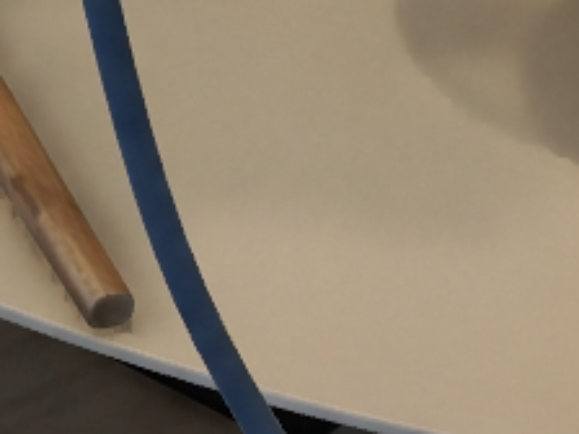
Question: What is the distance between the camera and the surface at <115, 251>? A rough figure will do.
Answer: Approximately 87cm.

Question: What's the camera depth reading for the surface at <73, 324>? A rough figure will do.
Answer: About 84cm from the camera.

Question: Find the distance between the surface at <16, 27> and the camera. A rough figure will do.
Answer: Around 97cm.

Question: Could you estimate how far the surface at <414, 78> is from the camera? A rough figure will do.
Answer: It's roughly 95cm from the lens.

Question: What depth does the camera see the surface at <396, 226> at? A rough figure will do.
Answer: I'd estimate 88cm.

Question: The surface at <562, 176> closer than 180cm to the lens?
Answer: yes

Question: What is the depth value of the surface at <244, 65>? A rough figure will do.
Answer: I'd estimate 95cm.

